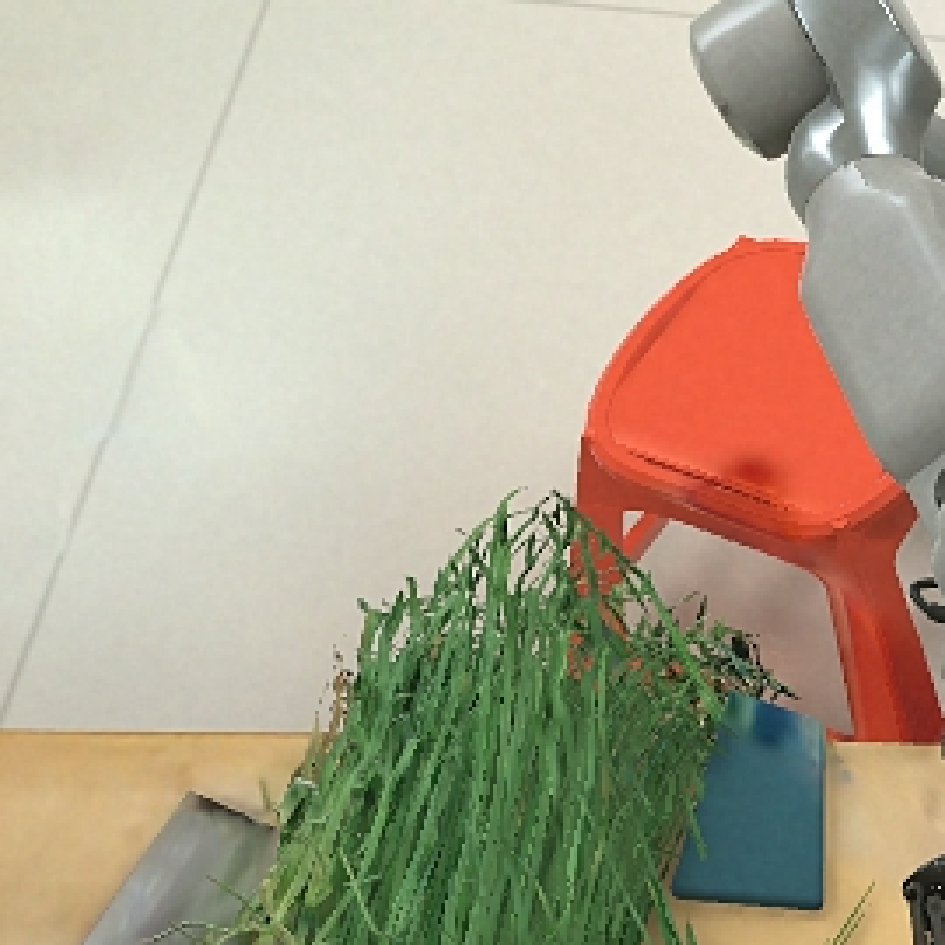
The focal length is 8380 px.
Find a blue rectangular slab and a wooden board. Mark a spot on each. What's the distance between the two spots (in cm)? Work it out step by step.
Blue rectangular slab: at (757, 852), depth ≈ 449.5 cm
Wooden board: at (1, 824), depth ≈ 457.5 cm
Offset across the image ≈ 41.5 cm
Depth offset = 457.5 - 449.5 = 8.0 cm
Total distance = sqrt(offset across the image^2 + depth offset^2) = sqrt(41.5^2 + 8.0^2) = 42.3 cm
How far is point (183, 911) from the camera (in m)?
4.517
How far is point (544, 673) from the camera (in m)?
4.587
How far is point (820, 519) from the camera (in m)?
5.307
